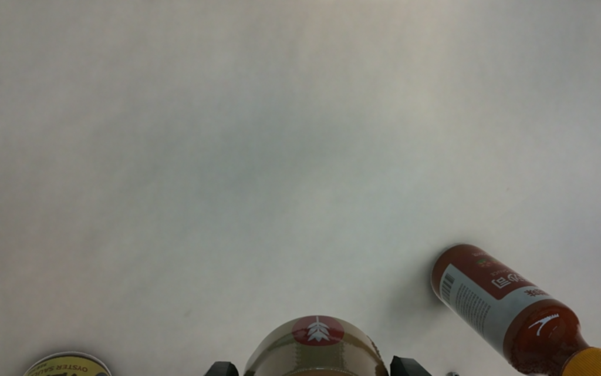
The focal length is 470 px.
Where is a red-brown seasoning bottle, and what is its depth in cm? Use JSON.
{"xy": [547, 336], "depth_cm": 26.8}
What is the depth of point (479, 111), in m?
0.332
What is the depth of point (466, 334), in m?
0.394
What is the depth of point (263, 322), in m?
0.334
